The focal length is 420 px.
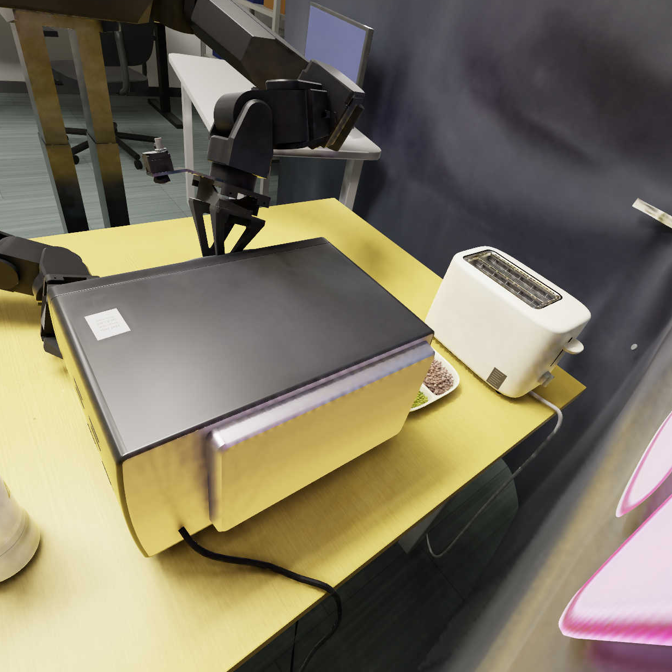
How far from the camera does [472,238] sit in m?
1.451

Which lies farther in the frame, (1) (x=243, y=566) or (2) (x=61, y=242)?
(2) (x=61, y=242)

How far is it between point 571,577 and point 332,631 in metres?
0.374

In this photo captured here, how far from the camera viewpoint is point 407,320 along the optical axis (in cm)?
48.1

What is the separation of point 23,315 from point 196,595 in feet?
1.643

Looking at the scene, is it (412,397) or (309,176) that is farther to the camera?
(309,176)

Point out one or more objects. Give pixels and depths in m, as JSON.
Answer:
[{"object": "white compartment tray", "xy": [450, 368], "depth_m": 0.711}, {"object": "white toaster", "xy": [483, 311], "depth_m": 0.673}, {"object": "black toaster oven", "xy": [261, 341], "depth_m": 0.411}]

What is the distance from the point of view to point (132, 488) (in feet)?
1.067

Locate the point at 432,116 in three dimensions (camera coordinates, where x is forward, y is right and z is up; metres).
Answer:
(1.444, 0.332, 0.755)

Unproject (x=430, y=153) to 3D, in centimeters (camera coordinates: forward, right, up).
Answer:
(149.0, 33.8, 64.9)

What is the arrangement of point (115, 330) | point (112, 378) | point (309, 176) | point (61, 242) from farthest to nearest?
point (309, 176) → point (61, 242) → point (115, 330) → point (112, 378)

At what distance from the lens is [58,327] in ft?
1.313

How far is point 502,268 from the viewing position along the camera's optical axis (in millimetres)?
736

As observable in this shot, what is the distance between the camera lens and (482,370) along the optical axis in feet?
2.323

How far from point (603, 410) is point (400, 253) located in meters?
0.640

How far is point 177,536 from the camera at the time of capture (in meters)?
0.416

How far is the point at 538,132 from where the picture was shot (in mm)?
1181

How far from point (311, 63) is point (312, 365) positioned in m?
0.489
